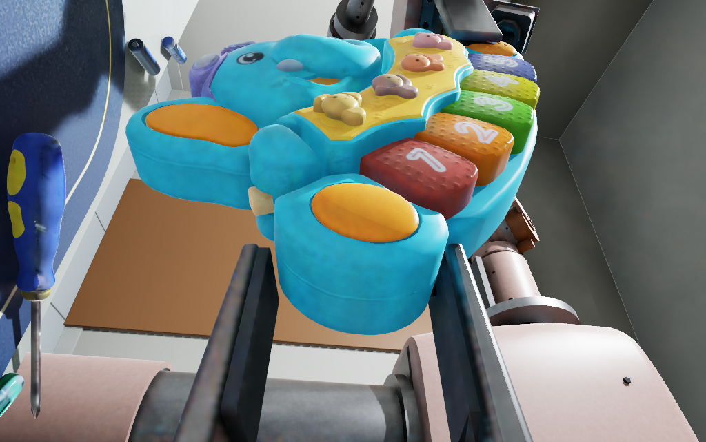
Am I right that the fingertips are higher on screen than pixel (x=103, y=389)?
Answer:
Yes.
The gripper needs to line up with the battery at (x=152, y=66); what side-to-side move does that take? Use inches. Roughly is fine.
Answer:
8 to the left
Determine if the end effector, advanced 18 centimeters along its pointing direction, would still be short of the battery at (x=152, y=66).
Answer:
Yes.
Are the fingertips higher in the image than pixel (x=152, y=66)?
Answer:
No.
